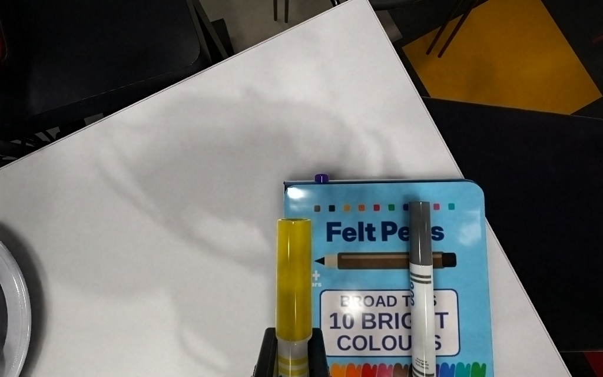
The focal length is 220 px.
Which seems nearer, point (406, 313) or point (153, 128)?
point (406, 313)

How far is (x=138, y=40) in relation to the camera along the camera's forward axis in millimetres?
195

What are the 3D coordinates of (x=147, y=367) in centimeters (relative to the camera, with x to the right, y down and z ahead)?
(-13.1, 15.2, 18.8)

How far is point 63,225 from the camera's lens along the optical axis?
196mm

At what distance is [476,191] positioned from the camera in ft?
0.57

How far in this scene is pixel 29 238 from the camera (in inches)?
7.71

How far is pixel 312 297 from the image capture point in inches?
6.72

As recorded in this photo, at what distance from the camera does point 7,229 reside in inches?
7.74

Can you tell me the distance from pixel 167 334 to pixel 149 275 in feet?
0.17

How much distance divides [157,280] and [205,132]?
0.14 m

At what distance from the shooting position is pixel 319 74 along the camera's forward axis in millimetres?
201

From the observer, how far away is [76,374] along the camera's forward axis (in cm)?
18.8

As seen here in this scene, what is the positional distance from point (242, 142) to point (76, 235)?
168mm

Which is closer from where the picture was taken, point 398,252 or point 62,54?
point 398,252

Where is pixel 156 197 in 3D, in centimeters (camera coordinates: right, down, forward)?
(-12.9, 0.8, 19.6)

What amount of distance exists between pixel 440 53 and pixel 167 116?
1.15 meters
